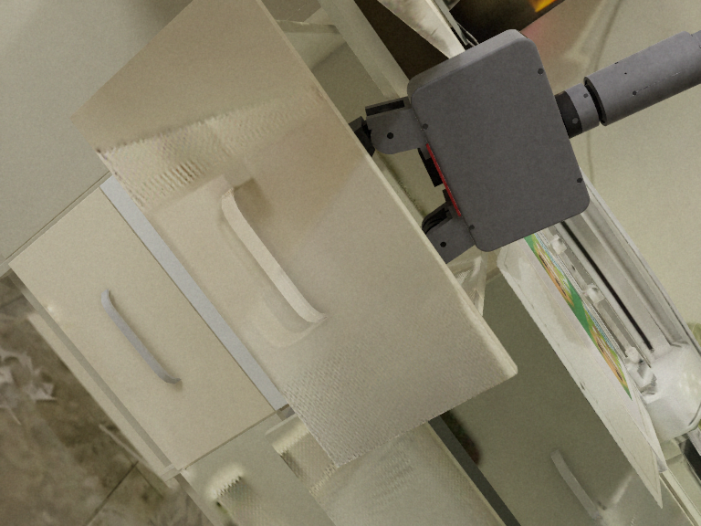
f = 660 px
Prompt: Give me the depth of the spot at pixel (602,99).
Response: Approx. 567 millimetres

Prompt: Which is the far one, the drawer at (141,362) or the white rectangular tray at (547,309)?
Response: The drawer

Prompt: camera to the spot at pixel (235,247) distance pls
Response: Approx. 602 millimetres

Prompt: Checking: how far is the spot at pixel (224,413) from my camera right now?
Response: Approx. 1014 millimetres

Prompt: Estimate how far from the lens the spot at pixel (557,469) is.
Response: Approx. 940 millimetres

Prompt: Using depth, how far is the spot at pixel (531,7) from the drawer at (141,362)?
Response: Approx. 804 millimetres

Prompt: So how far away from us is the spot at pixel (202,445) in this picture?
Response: Approx. 1038 millimetres

